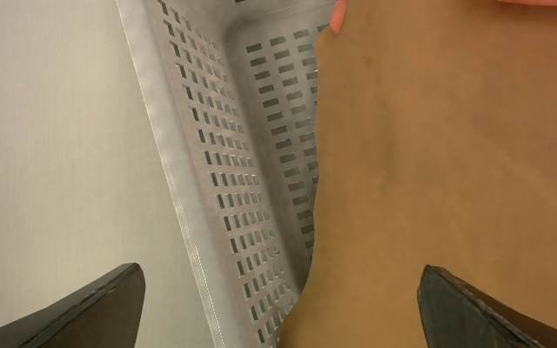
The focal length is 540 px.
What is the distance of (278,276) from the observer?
292 mm

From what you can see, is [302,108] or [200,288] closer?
[200,288]

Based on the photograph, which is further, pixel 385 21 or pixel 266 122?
pixel 266 122

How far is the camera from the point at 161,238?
0.326 m

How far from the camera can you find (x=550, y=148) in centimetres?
23.8

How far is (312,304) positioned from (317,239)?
0.037 metres

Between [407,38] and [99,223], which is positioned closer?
[407,38]

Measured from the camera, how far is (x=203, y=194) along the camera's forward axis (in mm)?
223

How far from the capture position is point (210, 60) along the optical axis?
29.3 cm

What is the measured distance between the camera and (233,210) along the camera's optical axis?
10.00 inches

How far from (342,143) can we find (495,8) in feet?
0.305

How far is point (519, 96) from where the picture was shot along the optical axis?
0.775 ft

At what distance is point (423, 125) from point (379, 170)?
0.029 m

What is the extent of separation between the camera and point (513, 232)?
24.5 cm

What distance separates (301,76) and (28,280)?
0.680 feet

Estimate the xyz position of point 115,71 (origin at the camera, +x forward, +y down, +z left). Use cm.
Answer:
(33.4, -6.4, 10.2)

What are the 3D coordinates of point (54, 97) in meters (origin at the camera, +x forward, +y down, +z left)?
(0.332, -0.047, 0.139)

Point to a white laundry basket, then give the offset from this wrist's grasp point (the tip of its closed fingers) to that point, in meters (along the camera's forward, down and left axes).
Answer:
[193,193], offset (0.077, -0.015, 0.036)
